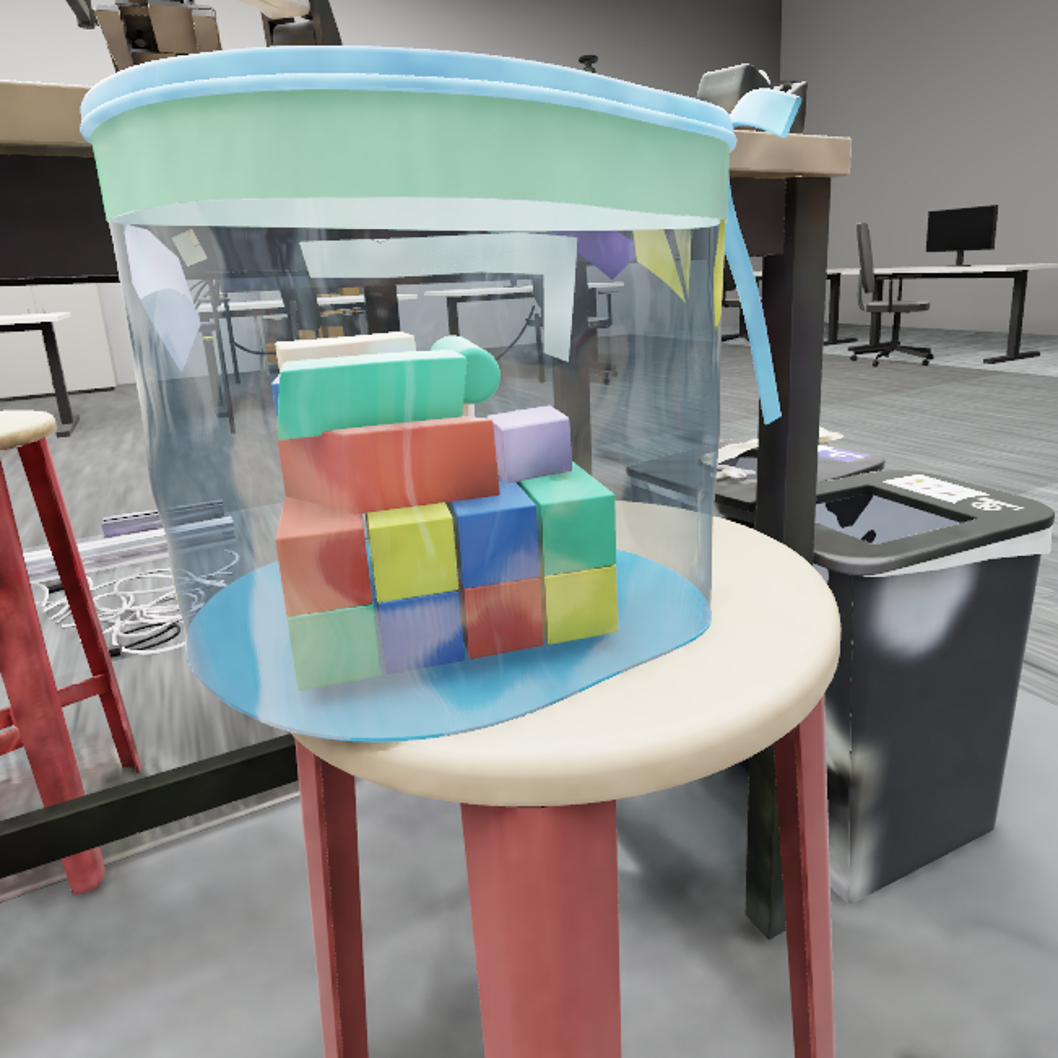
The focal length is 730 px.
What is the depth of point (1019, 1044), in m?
0.82
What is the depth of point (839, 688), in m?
0.90
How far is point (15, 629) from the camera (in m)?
1.00
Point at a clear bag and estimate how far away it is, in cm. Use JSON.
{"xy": [335, 312], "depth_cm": 26.0}
